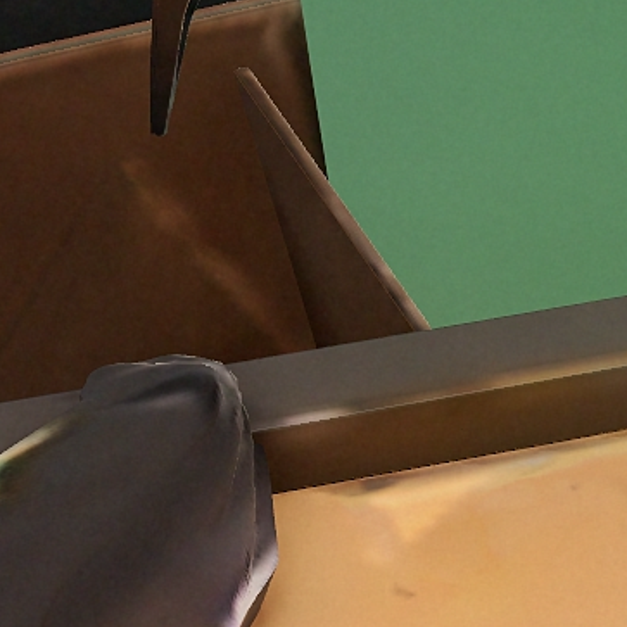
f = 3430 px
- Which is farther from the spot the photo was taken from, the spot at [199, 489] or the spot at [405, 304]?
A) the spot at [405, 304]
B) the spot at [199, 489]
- A) the spot at [405, 304]
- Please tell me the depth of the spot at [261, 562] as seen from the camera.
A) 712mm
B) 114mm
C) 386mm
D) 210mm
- A) 712mm
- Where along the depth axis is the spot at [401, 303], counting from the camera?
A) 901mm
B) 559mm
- A) 901mm
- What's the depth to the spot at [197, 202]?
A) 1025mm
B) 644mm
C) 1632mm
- A) 1025mm
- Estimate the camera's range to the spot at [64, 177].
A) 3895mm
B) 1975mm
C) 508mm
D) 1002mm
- D) 1002mm
